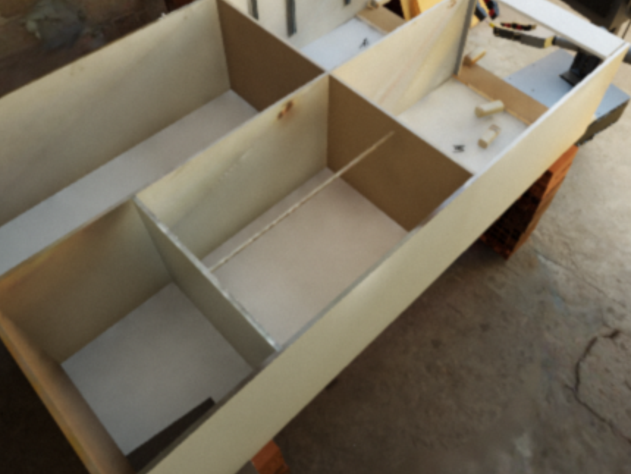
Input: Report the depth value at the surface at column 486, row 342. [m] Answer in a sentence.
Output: Along the camera's viewing axis, the surface at column 486, row 342 is 2.60 meters out.
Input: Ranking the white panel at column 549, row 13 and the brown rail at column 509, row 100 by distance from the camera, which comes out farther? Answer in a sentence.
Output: Out of the white panel at column 549, row 13 and the brown rail at column 509, row 100, the one further from the camera is the brown rail.
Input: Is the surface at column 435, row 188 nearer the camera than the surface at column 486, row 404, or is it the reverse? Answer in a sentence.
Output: Of the surface at column 435, row 188 and the surface at column 486, row 404, nearest the camera position is the surface at column 435, row 188.
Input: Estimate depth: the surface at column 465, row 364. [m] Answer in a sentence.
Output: From the viewpoint of this photo, the surface at column 465, row 364 is 2.54 meters away.
